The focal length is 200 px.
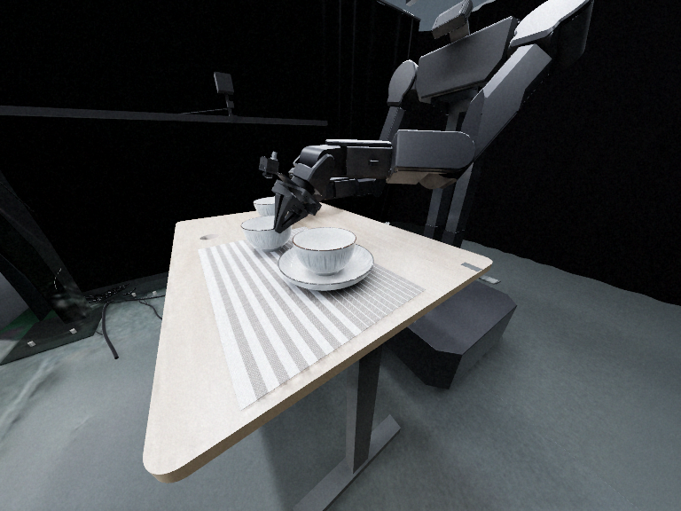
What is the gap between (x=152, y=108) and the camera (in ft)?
3.93

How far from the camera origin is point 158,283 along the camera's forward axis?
5.065 feet

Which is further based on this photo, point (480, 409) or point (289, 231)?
point (480, 409)

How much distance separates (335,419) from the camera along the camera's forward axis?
74.1 cm

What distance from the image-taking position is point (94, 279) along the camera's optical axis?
4.747 feet

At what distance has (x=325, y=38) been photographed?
157.6 cm

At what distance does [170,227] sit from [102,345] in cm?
83.6

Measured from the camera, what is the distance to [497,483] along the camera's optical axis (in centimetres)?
59.3

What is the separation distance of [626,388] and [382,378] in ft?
3.35

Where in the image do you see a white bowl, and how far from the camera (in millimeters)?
[325,256], 317 millimeters

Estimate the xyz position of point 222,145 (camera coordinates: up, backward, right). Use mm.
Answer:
(812, -1458, -870)

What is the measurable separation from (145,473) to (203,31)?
213.5cm

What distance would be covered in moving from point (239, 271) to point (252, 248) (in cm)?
11.4

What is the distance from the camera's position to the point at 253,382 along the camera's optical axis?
0.666ft

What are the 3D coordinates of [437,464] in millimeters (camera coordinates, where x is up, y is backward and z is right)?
(-665, -631, 309)

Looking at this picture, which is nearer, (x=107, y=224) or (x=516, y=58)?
(x=516, y=58)

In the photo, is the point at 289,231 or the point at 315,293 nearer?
the point at 315,293

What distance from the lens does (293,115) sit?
1.64 m
